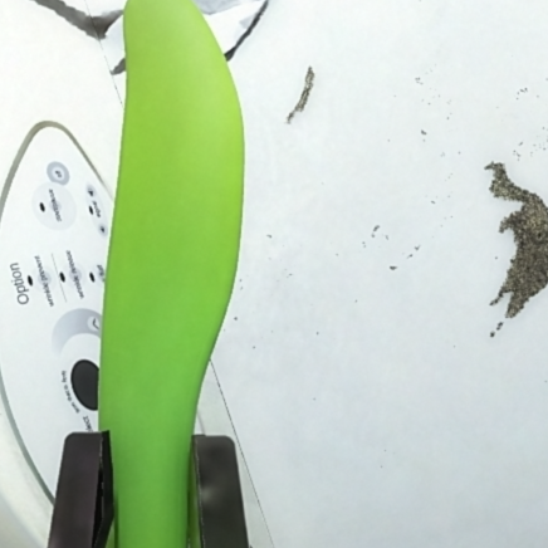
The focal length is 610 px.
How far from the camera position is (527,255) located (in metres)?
0.379

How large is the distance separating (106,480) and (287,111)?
1.203 ft

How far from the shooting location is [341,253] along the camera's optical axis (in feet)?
1.353

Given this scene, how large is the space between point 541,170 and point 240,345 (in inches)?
9.43

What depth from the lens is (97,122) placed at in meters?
0.426

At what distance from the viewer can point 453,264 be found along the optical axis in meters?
0.394

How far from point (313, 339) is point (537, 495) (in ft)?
0.638

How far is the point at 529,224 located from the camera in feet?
1.241

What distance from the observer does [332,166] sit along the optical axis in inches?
16.21

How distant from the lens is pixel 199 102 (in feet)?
0.350

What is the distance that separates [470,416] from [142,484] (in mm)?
341

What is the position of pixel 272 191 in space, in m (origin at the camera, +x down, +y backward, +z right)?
(-0.057, -0.423, -0.001)

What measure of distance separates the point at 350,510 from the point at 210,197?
1.201 feet

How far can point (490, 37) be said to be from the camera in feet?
1.247

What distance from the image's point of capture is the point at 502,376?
0.387 m

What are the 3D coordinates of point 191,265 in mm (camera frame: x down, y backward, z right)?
(-1, -101, -14)

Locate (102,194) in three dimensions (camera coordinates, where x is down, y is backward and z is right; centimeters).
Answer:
(-5.6, -40.8, -11.8)
